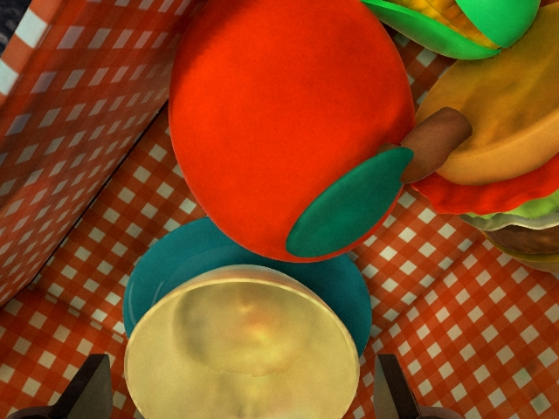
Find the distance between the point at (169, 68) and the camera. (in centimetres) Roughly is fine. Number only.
17
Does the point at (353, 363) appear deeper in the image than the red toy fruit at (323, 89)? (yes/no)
yes
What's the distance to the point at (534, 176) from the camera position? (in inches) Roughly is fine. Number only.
5
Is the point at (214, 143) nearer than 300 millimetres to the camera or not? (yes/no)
yes
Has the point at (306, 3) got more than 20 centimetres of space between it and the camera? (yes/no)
no
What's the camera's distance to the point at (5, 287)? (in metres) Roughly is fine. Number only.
0.20
